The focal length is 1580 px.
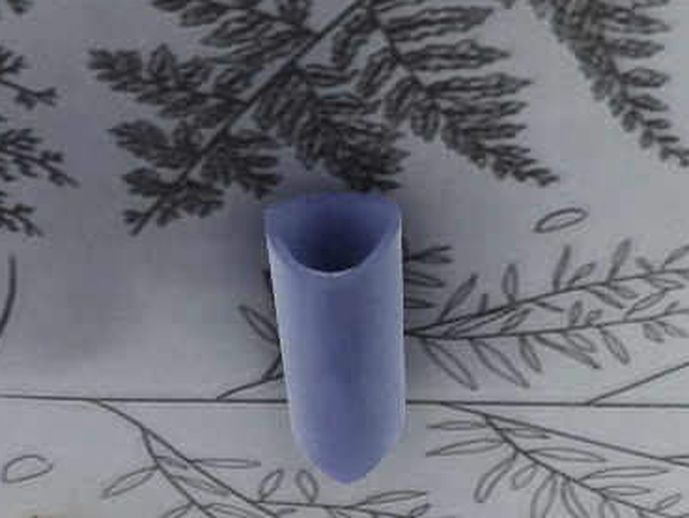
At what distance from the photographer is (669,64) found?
0.14 metres

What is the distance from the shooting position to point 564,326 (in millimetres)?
163

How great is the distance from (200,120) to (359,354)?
26 mm

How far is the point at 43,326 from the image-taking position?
16.5 centimetres

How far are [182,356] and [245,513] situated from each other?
0.03 m

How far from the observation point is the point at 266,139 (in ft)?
0.47

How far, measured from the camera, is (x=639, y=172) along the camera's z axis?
0.482ft

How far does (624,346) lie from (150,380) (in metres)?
0.05

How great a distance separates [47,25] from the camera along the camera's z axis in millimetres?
136

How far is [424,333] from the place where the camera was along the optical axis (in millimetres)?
164

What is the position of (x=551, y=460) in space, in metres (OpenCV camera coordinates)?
(0.024, 0.023, 0.179)

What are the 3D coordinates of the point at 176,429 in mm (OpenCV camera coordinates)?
(-19, 19, 177)

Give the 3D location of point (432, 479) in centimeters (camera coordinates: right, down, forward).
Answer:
(1.0, 2.5, 18.3)

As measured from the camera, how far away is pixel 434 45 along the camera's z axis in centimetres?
13.7

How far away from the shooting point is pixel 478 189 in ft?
0.49

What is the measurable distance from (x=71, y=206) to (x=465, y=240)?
38mm

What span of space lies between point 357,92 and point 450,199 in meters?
0.02
